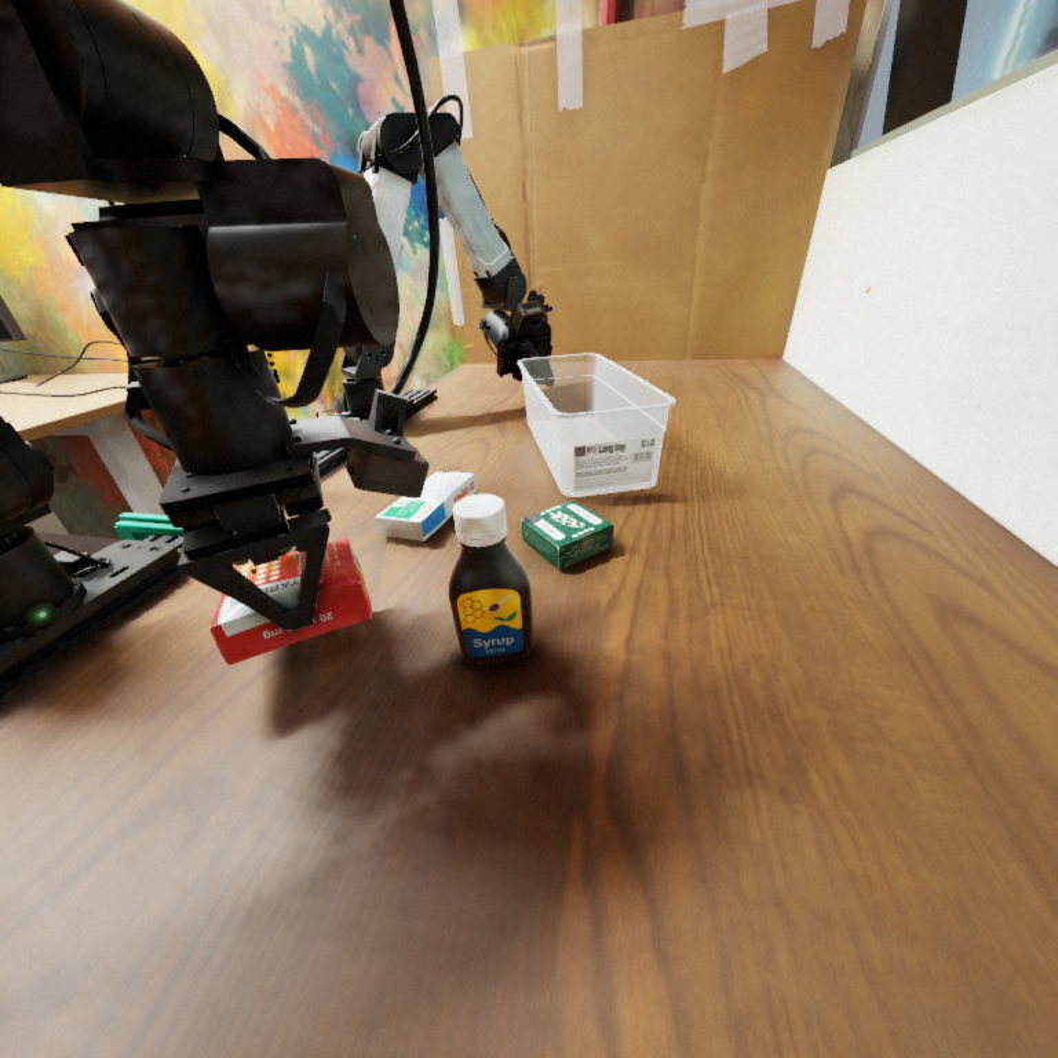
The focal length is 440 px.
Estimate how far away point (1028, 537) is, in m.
0.38
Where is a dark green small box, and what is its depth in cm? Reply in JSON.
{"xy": [568, 526], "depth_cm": 39.7}
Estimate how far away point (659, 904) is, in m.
0.18
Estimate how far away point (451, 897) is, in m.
0.19
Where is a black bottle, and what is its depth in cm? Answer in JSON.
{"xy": [506, 631], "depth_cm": 28.3}
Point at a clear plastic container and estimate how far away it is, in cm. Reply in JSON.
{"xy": [610, 445], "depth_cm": 46.5}
